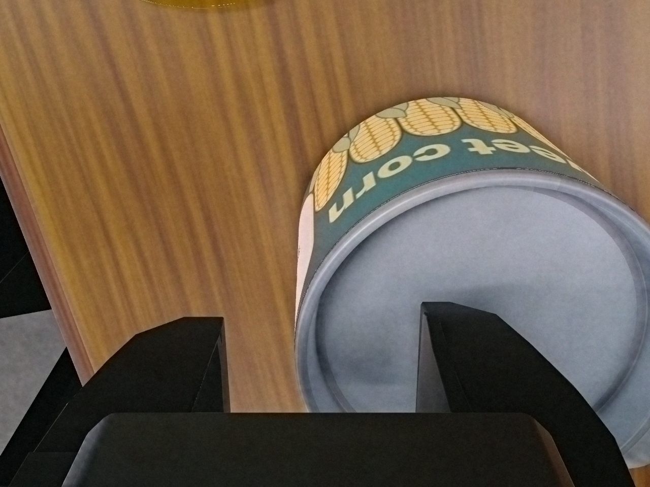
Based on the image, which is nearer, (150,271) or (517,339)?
(517,339)

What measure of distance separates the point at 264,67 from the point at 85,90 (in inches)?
1.56

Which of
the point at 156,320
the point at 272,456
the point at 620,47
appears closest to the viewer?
the point at 272,456

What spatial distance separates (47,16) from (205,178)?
4.7cm

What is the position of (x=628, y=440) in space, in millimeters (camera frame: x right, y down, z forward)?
(53, 35, 124)

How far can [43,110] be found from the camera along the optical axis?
6.14 inches

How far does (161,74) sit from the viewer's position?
15.3cm

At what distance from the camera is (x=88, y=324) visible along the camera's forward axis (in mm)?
177

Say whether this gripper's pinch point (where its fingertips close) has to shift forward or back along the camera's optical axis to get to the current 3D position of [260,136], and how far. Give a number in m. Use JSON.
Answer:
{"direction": "forward", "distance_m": 0.046}

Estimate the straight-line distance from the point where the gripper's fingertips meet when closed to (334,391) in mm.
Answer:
17

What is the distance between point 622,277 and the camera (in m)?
0.121

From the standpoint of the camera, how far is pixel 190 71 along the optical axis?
6.04 inches

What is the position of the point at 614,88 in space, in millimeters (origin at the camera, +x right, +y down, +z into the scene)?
(64, -35, 157)

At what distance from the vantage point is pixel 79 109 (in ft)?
0.512

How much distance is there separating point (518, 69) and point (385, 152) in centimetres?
4.6

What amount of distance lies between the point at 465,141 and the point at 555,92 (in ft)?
0.156

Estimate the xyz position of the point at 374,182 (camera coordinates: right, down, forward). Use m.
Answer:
(0.008, -0.010, 0.119)

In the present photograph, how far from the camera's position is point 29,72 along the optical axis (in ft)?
0.501

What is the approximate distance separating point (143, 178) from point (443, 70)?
0.072 metres

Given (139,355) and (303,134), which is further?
(303,134)

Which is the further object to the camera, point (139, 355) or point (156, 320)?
point (156, 320)

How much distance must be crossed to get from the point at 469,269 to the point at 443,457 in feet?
0.273

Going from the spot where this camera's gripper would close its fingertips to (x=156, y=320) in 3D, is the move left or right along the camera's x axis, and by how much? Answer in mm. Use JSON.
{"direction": "left", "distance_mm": 42}

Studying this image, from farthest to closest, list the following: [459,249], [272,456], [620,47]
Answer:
[620,47] > [459,249] > [272,456]

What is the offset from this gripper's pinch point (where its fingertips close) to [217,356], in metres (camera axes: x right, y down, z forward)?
(-0.015, -0.004, -0.011)

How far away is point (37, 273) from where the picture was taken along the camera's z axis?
77.8cm

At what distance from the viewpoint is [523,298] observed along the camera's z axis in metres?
0.122
